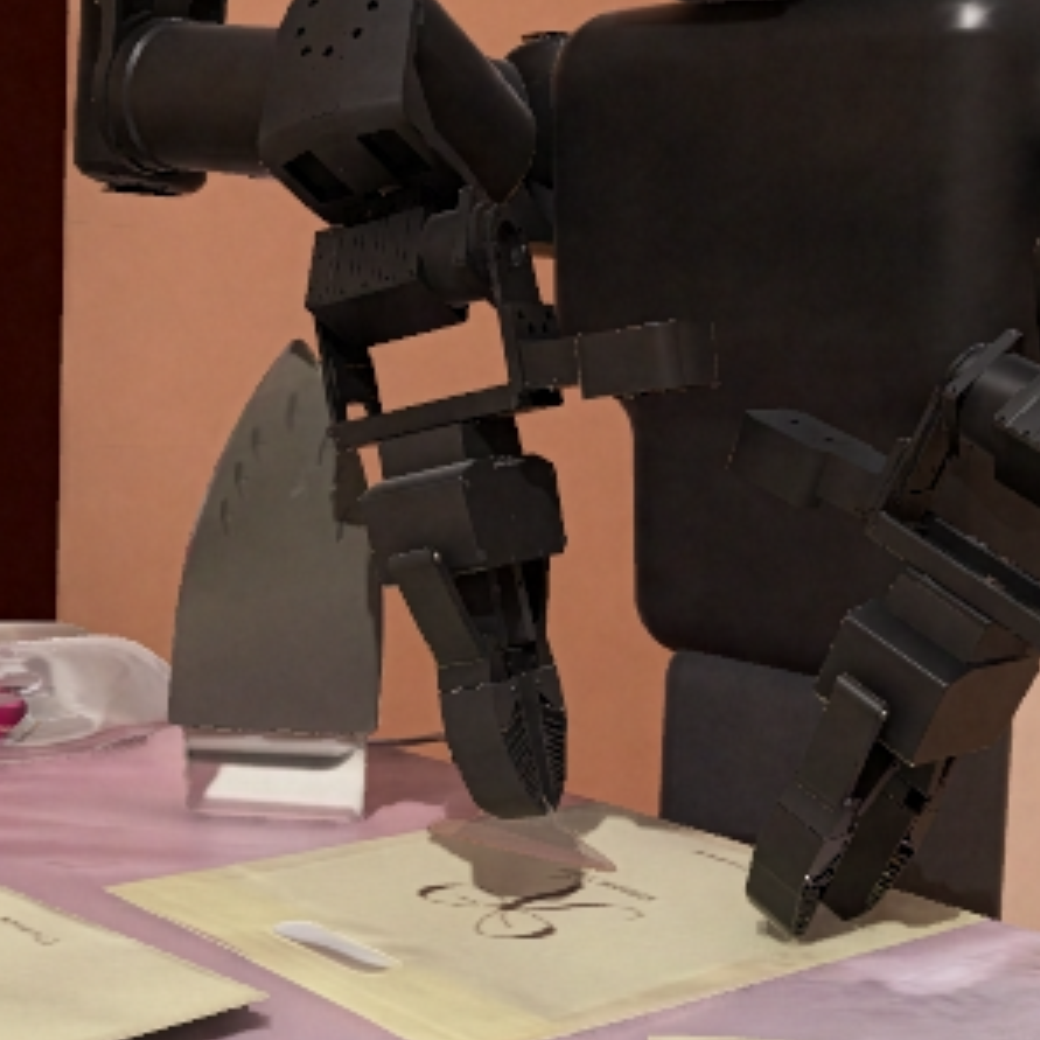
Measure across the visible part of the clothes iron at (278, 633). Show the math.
Physical size ≈ 25.7 cm
Edges: (266, 818), (298, 340)
Apparent size = √((298 - 266)² + (818 - 340)²) = 479 px
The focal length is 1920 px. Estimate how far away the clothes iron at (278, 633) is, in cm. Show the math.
Depth = focal length · physical size / apparent size = 1920 · 25.7 / 479 = 103.0 cm
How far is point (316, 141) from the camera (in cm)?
82.2
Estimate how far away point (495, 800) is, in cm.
82.7
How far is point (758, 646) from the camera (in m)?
1.09
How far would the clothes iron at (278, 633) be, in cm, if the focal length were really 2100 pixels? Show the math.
Depth = focal length · physical size / apparent size = 2100 · 25.7 / 479 = 112.7 cm
